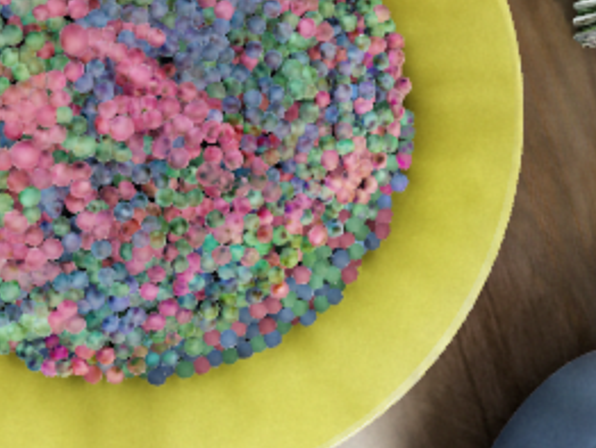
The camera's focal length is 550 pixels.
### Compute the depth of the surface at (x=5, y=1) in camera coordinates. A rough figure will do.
11 centimeters

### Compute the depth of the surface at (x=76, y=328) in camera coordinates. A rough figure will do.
13 centimeters

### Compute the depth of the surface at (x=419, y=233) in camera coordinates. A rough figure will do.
15 centimeters

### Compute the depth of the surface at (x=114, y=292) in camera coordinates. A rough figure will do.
13 centimeters

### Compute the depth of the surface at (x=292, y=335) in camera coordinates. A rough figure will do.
15 centimeters

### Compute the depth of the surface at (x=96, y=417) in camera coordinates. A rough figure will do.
13 centimeters

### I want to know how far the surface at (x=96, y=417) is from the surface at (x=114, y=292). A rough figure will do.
3 centimeters

